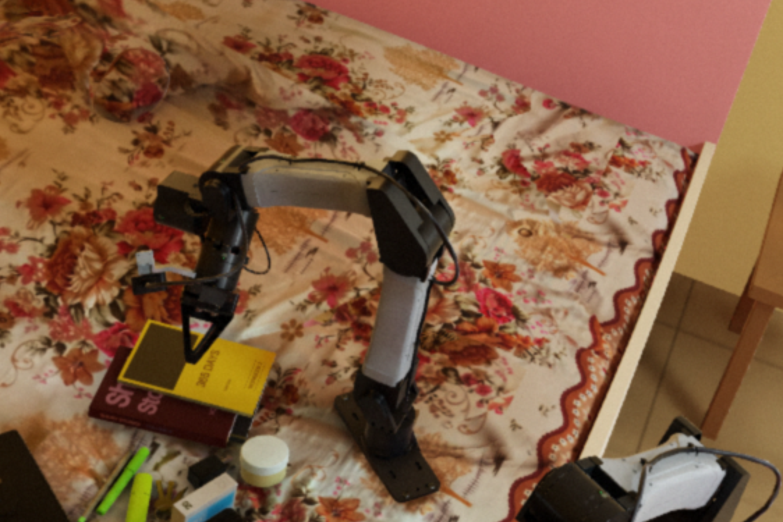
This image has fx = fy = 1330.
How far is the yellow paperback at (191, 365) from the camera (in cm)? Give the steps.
Actual span: about 18.3 cm
Opposite edges: (132, 350), (263, 385)
Span in the image = sqrt((263 - 132)^2 + (385 - 350)^2) = 136 px
Distance from the camera = focal length * actual span / span in the image = 1330 * 18.3 / 136 = 179.0 cm
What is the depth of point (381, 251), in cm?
158.4
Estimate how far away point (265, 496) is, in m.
1.719
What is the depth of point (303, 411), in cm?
187.0
